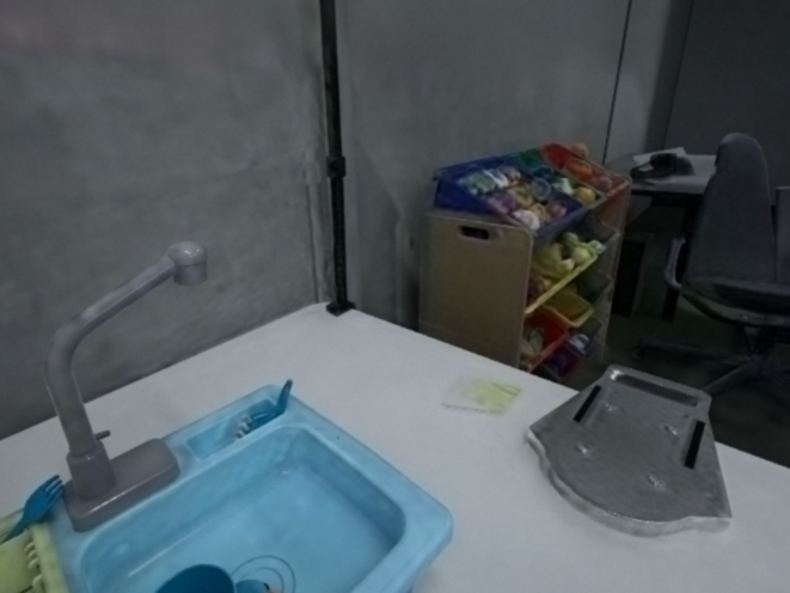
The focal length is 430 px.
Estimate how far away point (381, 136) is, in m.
1.154
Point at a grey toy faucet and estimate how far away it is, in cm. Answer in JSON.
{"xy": [117, 484], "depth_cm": 35.0}
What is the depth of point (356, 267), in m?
1.162
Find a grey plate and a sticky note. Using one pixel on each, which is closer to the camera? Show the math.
Grey plate: pixel (660, 456), depth: about 47.2 cm
Sticky note: pixel (469, 397), depth: about 61.0 cm
Compare the depths: 47.2 < 61.0
Answer: grey plate
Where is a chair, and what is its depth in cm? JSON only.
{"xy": [736, 225], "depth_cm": 147.0}
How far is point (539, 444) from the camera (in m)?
0.501
